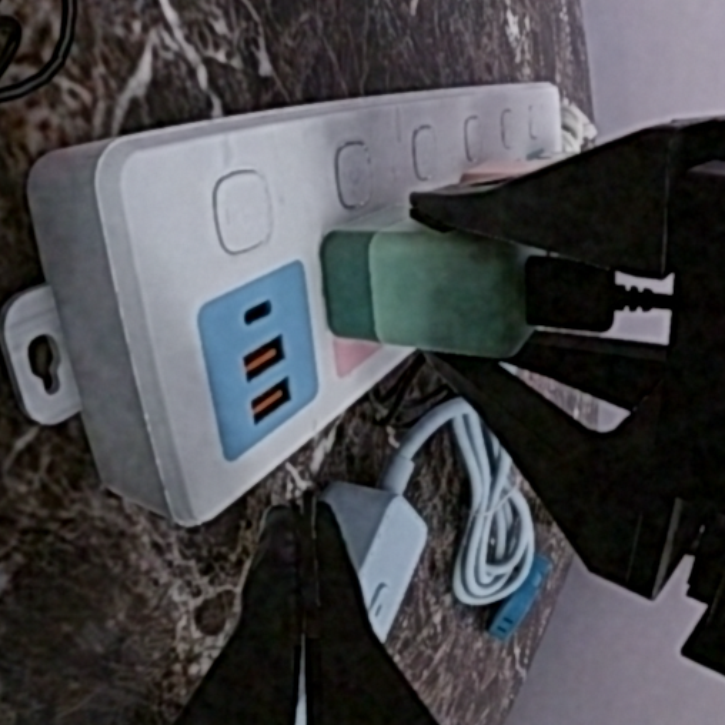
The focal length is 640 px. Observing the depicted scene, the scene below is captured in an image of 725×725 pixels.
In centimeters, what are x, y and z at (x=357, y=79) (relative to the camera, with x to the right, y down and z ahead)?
(0.0, -9.6, 20.2)

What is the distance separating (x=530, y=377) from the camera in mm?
445

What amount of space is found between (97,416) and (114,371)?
0.052 feet

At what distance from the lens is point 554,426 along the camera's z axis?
117mm

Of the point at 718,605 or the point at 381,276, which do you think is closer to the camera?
the point at 718,605

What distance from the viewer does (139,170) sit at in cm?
9.5

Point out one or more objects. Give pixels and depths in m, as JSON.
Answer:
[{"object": "white long power strip", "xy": [223, 313], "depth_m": 0.119}]

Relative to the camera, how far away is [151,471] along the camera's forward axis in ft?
0.383

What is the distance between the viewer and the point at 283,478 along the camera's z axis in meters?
0.198

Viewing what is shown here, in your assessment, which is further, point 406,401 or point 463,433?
point 463,433

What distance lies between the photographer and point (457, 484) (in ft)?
1.123

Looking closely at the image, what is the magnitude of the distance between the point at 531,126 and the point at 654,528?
0.231 m

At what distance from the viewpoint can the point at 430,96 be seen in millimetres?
186

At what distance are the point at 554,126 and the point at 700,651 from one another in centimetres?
28.5

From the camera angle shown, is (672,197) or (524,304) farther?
(524,304)

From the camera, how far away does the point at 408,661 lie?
330 mm

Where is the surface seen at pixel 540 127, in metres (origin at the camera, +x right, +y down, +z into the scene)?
(0.089, -0.113, 0.290)

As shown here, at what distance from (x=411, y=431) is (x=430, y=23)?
170 millimetres
